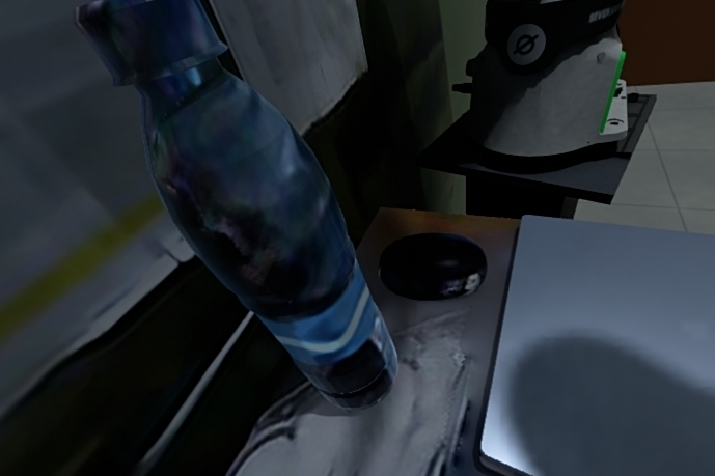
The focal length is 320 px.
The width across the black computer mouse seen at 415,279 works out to 0.060 m.
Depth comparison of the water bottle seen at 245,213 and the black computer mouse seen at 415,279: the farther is the black computer mouse.
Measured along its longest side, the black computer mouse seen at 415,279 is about 0.092 m.
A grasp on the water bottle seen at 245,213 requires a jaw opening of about 0.055 m.
